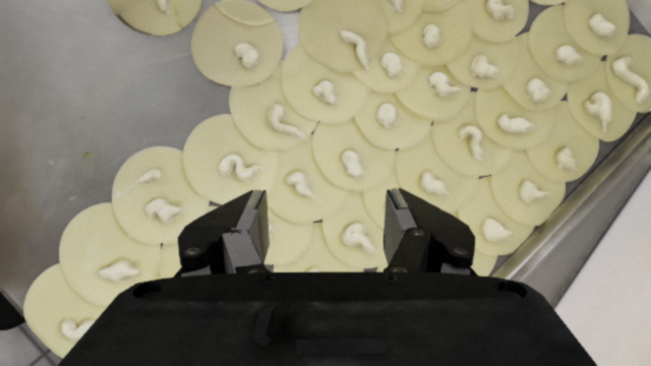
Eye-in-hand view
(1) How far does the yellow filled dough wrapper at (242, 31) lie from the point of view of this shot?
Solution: 14.8 inches
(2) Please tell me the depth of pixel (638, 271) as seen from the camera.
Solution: 13.1 inches
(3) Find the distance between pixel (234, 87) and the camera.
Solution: 14.6 inches
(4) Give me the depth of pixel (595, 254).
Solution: 15.3 inches
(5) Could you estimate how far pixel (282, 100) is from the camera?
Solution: 14.8 inches
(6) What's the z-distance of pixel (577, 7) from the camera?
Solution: 16.6 inches
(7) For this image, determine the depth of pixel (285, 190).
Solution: 14.6 inches
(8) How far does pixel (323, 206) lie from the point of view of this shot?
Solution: 14.8 inches
